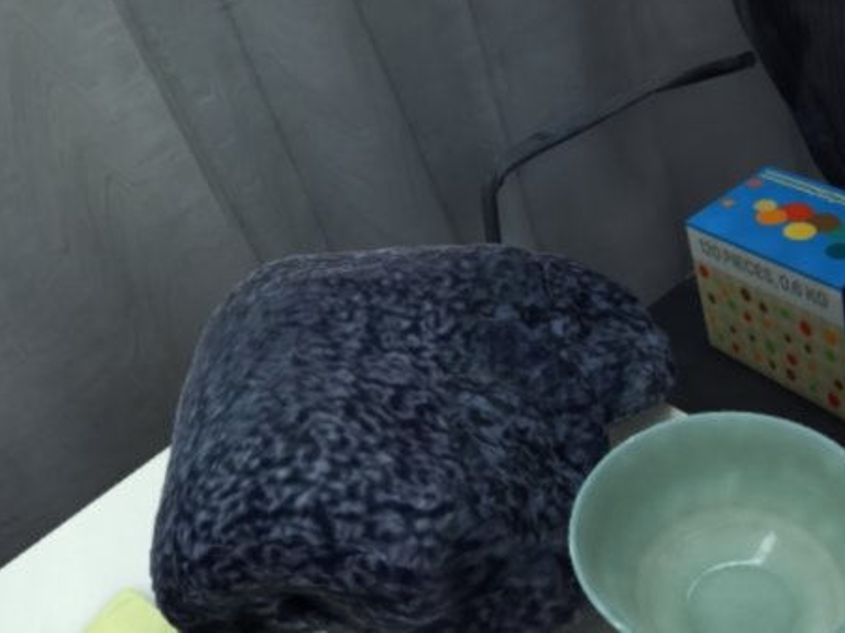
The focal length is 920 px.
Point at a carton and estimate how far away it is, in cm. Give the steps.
Pixel: (791, 253)
Opposite edges: (783, 385), (824, 183)
Size in the image = √((824 − 783)² + (385 − 183)²) = 206 px
Real size ≈ 25.7 cm
Depth = focal length × real size / size in the image = 920 × 25.7 / 206 = 114.8 cm
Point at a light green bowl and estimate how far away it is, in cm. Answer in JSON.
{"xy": [769, 566], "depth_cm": 55.8}
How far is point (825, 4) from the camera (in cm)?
123.0
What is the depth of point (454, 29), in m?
1.254
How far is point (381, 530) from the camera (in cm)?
49.1
